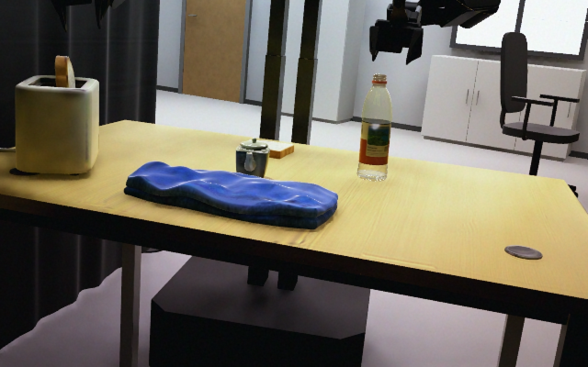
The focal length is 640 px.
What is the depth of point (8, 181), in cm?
110.7
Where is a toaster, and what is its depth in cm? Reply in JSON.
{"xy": [61, 132], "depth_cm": 113.0}
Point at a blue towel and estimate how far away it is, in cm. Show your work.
Pixel: (150, 177)
Endpoints: (126, 180), (335, 210)
Span in pixels = √((335 − 126)² + (210 − 180)²) = 211 px
Physical span ≈ 35.5 cm
Depth = focal length × physical span ÷ span in pixels = 640 × 35.5 ÷ 211 = 107.7 cm
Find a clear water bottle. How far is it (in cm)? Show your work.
Pixel: (374, 138)
Endpoints: (371, 181), (380, 74)
Span in pixels = √((380 − 371)² + (181 − 74)²) = 107 px
Physical span ≈ 22.2 cm
Depth = focal length × physical span ÷ span in pixels = 640 × 22.2 ÷ 107 = 132.8 cm
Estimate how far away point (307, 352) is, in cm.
169.8
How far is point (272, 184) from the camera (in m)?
1.07
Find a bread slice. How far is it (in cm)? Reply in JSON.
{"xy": [62, 66], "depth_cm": 114.2}
